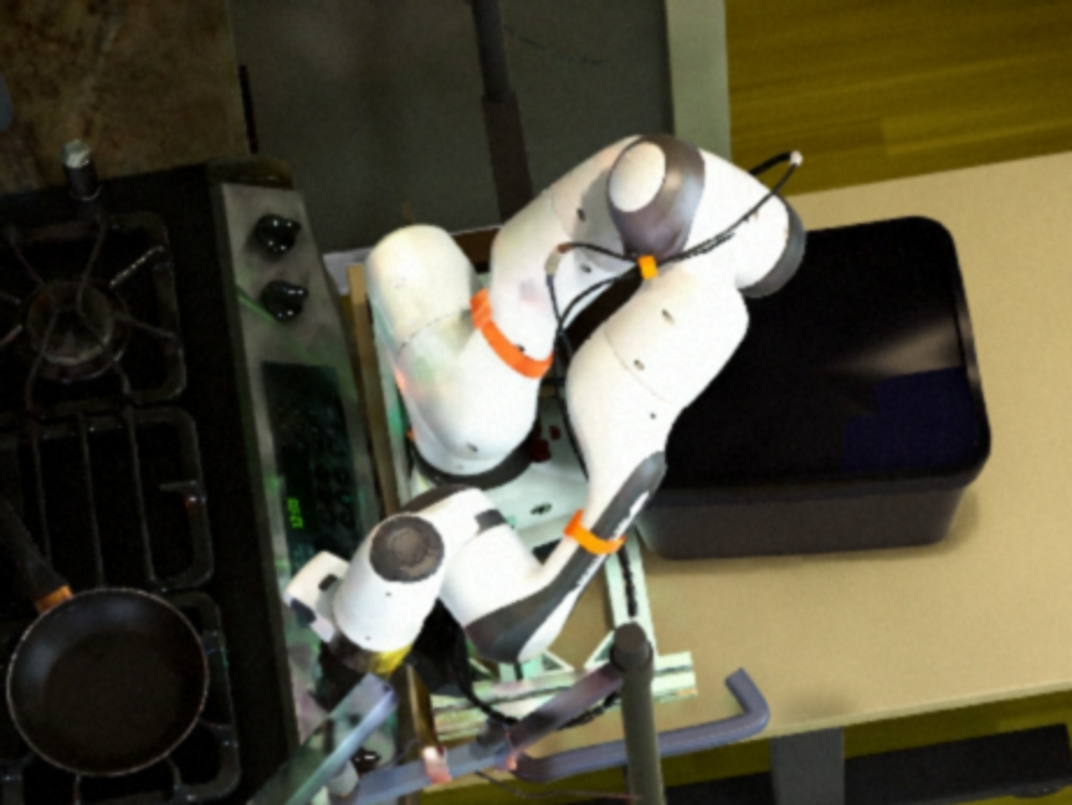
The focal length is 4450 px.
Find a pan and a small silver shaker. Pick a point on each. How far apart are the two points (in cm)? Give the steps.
Pan: at (87, 659), depth ~ 449.2 cm
Small silver shaker: at (84, 187), depth ~ 475.5 cm
Gap in the image plane ~ 49.3 cm
Depth gap = 475.5 - 449.2 = 26.3 cm
Straight-line distance = sqrt(gap in the image plane**2 + depth gap**2) = sqrt(49.3**2 + 26.3**2) = 55.9 cm
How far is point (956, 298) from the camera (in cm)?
451.1
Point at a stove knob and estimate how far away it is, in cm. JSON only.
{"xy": [287, 301], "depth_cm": 473.2}
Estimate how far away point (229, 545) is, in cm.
460.2
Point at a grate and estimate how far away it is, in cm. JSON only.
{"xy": [140, 419], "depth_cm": 463.6}
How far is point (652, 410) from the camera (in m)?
4.14
